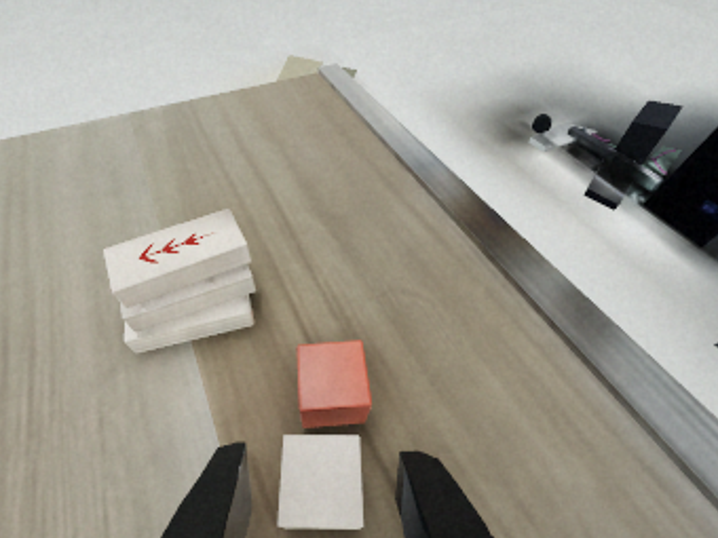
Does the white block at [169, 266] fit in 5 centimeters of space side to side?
yes
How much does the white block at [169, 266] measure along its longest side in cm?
6.0 centimeters end to end.
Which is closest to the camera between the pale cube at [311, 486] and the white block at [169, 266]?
Closer: the pale cube
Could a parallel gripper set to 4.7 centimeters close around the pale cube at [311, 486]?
yes
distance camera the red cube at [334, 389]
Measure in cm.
It's 14.7 centimeters away.
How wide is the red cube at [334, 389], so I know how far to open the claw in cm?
It's about 2.9 centimeters across.
